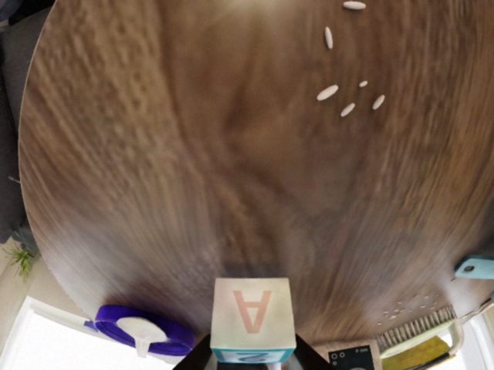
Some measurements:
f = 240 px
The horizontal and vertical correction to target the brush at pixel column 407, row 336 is eighteen centimetres right and thirteen centimetres down.
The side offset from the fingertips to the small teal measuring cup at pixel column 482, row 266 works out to eighteen centimetres right.
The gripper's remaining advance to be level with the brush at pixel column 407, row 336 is seven centimetres.
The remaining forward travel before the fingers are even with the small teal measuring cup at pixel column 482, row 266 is two centimetres.
